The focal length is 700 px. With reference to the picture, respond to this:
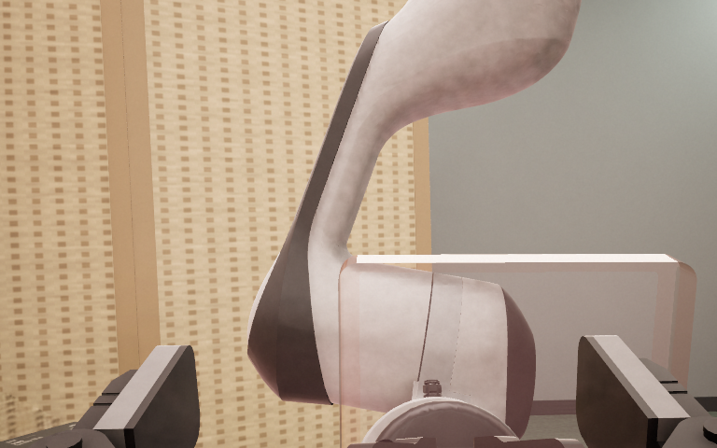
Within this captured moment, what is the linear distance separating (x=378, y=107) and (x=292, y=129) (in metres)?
0.81

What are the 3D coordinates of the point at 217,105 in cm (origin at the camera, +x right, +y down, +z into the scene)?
(-23.8, -20.0, 118.1)

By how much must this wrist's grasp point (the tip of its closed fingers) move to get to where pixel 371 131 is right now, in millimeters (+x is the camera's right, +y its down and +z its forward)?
(2, -93, 296)

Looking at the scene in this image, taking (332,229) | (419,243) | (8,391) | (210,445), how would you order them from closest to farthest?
(332,229), (8,391), (210,445), (419,243)

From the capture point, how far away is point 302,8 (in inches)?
49.36

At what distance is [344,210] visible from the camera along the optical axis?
0.45 meters

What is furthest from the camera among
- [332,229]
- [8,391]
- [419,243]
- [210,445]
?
[419,243]

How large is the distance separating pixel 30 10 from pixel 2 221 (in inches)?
13.03

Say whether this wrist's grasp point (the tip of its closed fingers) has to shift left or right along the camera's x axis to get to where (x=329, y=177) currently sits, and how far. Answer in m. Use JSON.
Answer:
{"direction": "left", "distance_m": 0.025}

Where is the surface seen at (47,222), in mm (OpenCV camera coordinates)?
(-486, -2, 1090)

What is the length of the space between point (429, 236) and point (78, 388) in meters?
0.68

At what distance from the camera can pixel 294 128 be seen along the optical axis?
4.078ft

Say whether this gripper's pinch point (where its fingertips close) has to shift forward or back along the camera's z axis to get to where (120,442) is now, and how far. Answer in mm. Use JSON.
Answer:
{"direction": "back", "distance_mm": 41}

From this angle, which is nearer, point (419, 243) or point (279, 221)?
point (279, 221)

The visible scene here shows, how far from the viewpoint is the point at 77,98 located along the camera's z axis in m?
1.10

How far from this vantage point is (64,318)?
3.591 feet

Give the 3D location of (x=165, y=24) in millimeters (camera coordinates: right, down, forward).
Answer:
(-316, -327, 1144)

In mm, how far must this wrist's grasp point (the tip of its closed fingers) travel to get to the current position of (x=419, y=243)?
1204

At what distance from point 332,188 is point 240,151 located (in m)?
0.78

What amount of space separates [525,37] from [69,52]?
0.88 m

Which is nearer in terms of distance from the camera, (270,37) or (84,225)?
(84,225)

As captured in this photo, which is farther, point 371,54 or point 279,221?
point 279,221

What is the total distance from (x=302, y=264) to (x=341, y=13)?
948 millimetres

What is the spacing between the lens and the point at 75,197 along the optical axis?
3.604 ft

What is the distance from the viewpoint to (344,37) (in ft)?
4.23

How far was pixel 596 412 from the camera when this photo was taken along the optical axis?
13.5cm

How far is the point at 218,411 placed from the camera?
117.4cm
